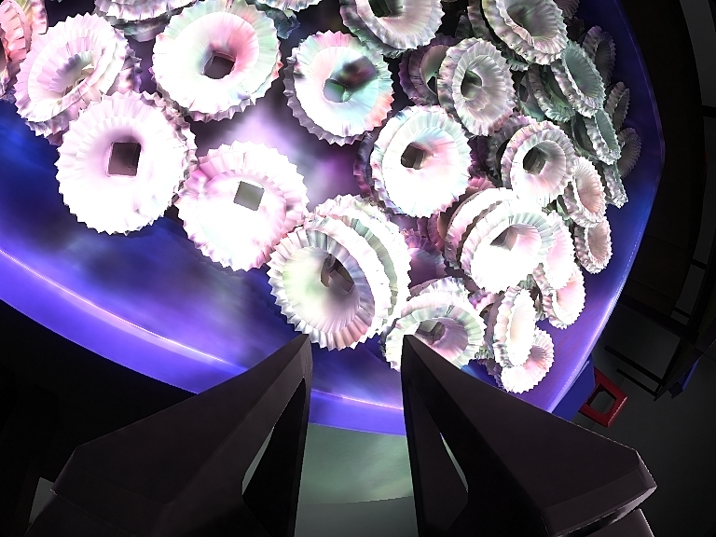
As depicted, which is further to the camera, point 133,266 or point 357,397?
point 357,397

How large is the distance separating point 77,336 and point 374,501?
1.640 meters

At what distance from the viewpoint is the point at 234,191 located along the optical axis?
0.156m

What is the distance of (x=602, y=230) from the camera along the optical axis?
24.3 cm

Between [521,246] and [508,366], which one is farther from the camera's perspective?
[508,366]

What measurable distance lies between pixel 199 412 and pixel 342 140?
0.152 meters

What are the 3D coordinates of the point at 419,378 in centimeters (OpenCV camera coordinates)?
(1.5, 2.6, 6.8)

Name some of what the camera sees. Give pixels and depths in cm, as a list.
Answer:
- white ruffled ring (355, 312): 13.1 cm
- white serrated ring (426, 179): 17.8 cm

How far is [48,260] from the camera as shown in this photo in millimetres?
69

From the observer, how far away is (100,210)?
10.3cm

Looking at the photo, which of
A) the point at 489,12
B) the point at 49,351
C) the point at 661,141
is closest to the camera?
the point at 489,12

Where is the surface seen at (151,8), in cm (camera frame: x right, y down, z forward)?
(-9.4, -11.9, 8.1)

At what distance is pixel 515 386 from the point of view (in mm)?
251

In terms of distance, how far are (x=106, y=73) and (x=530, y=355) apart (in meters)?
0.379

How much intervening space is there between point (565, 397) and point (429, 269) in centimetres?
53.6

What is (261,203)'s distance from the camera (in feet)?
0.538

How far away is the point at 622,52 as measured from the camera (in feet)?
0.527

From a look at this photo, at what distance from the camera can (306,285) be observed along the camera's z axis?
0.491 ft
